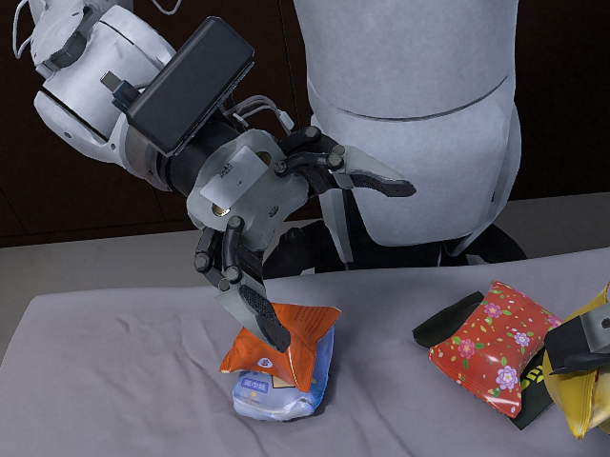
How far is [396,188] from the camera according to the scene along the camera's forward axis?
343 millimetres

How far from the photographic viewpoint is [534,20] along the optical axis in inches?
58.20

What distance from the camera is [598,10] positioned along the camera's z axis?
4.788ft

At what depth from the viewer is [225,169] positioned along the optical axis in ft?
1.190

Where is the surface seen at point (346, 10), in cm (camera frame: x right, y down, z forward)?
(3.6, -18.9, 49.0)

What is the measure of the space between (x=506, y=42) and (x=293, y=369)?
0.365 metres

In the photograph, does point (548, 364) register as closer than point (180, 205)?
Yes

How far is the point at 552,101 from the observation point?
5.318 ft

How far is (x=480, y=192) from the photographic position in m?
0.620

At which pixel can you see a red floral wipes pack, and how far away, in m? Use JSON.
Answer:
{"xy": [484, 365], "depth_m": 0.453}

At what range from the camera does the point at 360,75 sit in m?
0.532

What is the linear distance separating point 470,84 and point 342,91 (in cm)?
12.2

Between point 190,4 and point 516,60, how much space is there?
889mm

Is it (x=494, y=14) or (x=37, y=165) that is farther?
(x=37, y=165)

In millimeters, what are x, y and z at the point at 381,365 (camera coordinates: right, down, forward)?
(71, 127, 524)

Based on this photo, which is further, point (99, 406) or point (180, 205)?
point (180, 205)

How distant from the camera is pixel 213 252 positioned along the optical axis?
1.174 feet

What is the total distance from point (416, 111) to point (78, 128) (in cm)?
30.6
